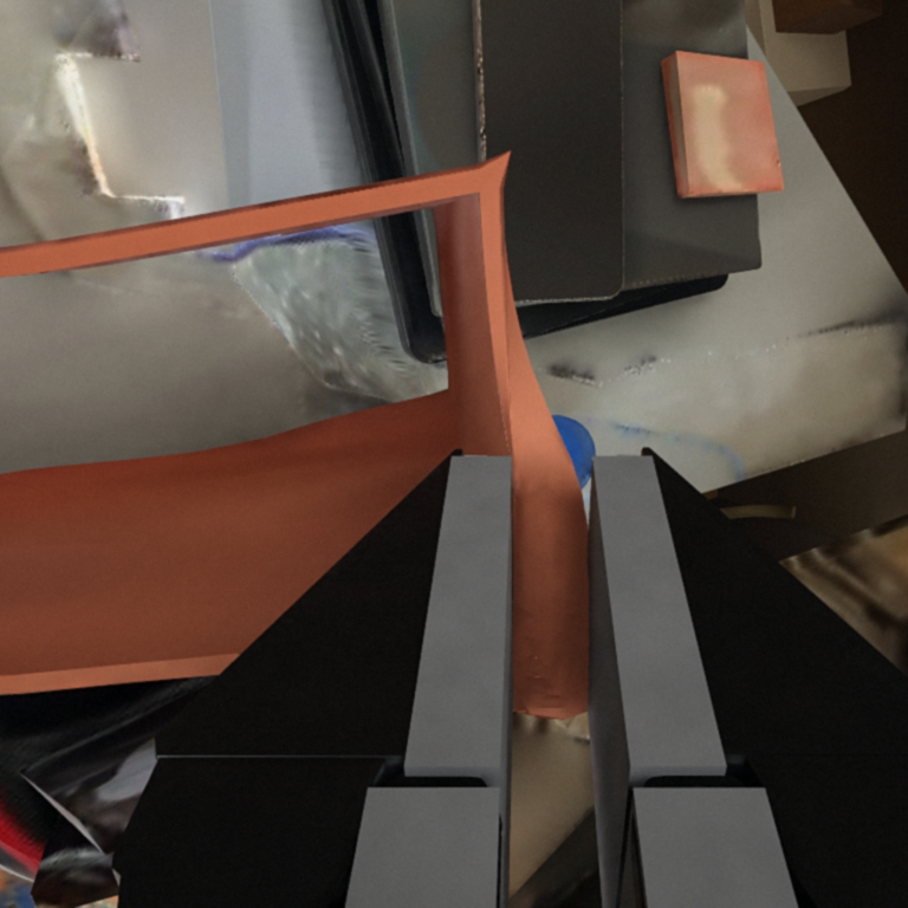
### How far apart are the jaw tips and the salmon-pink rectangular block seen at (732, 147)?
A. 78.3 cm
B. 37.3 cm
B

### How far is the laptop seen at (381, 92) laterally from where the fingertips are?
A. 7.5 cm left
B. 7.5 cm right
A

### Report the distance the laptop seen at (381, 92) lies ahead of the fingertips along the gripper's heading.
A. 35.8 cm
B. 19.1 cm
A

